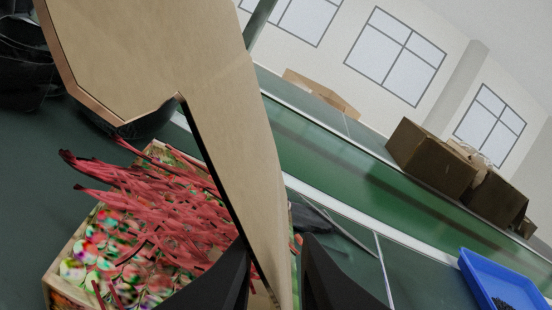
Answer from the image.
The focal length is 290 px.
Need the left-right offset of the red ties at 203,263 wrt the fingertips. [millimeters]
37 millimeters to the left
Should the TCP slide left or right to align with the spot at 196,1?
left
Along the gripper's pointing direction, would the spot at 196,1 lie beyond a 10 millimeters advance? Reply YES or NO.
YES
